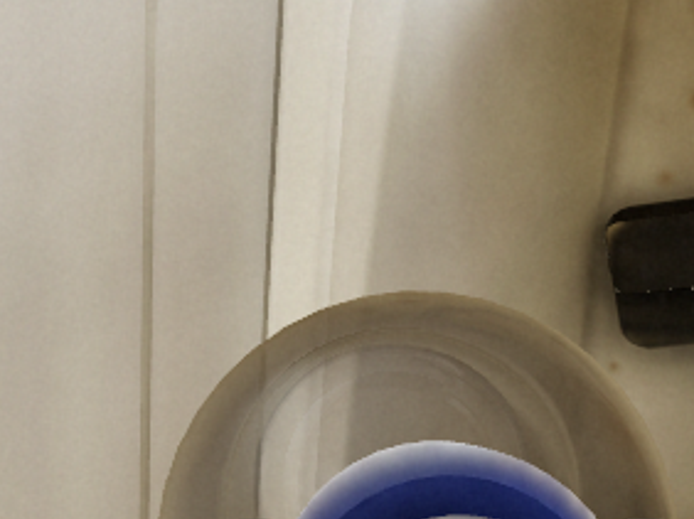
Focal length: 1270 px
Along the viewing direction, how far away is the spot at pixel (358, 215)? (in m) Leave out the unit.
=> 0.34
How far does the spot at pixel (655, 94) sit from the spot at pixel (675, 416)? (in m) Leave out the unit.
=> 0.15
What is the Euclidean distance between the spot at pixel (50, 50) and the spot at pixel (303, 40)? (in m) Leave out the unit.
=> 0.09
